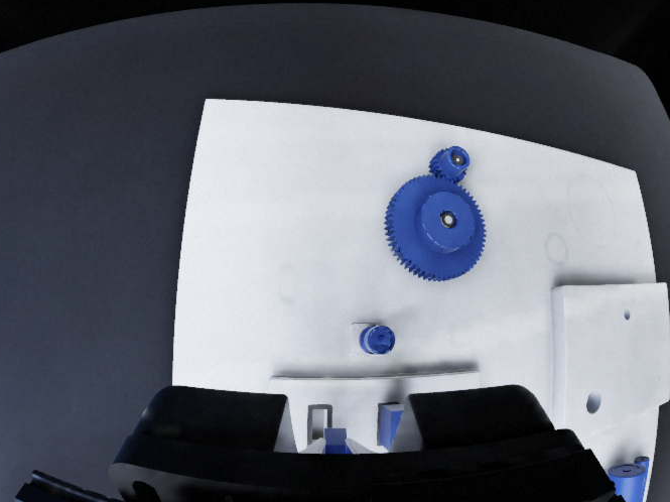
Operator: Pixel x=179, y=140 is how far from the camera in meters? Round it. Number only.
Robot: 0.20
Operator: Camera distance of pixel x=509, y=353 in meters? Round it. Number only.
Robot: 0.20
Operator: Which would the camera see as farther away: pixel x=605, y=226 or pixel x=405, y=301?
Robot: pixel x=605, y=226
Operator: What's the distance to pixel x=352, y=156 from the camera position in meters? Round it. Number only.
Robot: 0.21
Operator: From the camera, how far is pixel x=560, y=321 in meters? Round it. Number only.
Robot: 0.21
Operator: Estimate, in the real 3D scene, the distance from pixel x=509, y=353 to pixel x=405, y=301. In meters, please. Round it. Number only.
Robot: 0.08
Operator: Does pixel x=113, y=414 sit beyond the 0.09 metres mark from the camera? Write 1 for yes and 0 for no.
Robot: 1
